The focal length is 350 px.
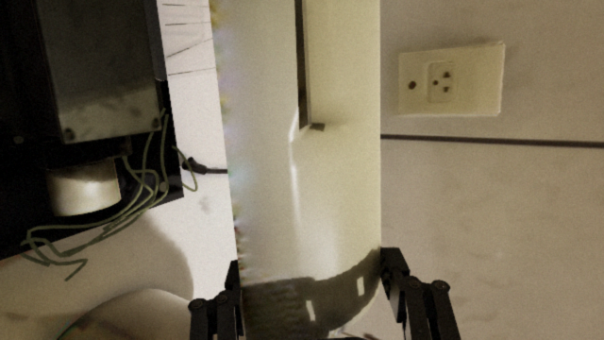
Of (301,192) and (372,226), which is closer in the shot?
(301,192)

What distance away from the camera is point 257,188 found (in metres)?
0.11

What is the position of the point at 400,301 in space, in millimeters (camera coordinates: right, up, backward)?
(41, -54, -144)

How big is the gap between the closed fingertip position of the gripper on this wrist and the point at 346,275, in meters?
0.04

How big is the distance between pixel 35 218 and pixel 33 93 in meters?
0.08

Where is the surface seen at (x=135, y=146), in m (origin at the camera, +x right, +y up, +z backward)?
(-0.136, 0.019, -0.286)

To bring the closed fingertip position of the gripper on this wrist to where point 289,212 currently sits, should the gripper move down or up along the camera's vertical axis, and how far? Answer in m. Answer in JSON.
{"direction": "up", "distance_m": 0.032}

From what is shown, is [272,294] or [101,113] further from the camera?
[101,113]

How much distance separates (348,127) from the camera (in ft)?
0.43

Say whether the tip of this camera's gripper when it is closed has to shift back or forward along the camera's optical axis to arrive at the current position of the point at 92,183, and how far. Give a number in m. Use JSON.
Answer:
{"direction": "forward", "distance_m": 0.071}

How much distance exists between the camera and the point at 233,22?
0.305 feet

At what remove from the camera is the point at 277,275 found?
0.406 ft

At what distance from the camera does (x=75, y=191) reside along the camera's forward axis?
238 millimetres

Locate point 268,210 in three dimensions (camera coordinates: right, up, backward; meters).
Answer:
(-0.011, -0.013, -0.114)

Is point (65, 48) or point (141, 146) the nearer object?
point (65, 48)

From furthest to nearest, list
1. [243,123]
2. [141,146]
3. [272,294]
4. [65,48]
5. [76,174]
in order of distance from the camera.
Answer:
1. [141,146]
2. [76,174]
3. [65,48]
4. [272,294]
5. [243,123]

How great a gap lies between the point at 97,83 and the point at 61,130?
0.03m

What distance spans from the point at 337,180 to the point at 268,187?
30 mm

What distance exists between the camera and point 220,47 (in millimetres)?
94

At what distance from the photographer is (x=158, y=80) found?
0.940ft

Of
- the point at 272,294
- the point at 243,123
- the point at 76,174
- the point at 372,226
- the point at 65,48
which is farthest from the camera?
the point at 76,174

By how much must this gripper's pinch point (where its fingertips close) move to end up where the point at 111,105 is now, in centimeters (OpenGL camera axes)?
(-12.3, 8.6, -4.1)

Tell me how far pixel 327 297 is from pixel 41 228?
0.682 feet

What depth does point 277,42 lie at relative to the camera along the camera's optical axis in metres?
0.10

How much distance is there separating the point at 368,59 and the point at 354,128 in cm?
2.9

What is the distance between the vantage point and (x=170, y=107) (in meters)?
0.31
